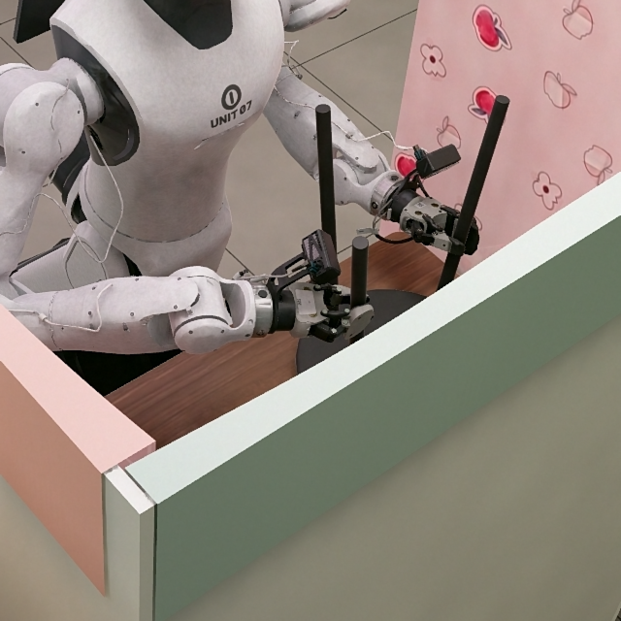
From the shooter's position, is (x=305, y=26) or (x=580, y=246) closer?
(x=580, y=246)

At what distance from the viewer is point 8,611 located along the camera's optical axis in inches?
67.60

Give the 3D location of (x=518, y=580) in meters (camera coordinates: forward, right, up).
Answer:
(2.128, 0.298, -0.387)

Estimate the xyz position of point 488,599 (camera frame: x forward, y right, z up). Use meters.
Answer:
(2.083, 0.249, -0.404)

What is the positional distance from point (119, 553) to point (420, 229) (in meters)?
1.129

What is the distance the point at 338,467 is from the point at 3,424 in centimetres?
32.1

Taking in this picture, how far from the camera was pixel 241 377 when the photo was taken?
2.363 m

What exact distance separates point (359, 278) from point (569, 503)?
0.427 meters

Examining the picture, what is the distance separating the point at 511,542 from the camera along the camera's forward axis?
1990 mm

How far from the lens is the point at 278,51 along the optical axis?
2115 millimetres

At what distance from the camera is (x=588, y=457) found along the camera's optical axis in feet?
6.500

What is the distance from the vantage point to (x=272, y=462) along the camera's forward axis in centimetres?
133.1

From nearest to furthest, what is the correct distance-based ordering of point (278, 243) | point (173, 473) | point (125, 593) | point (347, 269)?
point (173, 473) < point (125, 593) < point (347, 269) < point (278, 243)

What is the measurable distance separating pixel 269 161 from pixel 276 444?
2534 millimetres

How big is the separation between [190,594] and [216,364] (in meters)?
1.003

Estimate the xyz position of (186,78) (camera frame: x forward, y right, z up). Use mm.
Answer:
(2007, -167, 313)

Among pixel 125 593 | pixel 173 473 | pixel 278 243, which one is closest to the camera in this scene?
pixel 173 473

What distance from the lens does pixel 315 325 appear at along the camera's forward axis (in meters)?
2.028

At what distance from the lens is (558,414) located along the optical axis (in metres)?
1.789

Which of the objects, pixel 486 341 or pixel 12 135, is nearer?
pixel 486 341

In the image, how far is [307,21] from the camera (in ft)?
7.184

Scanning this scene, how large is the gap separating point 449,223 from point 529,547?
1.864ft
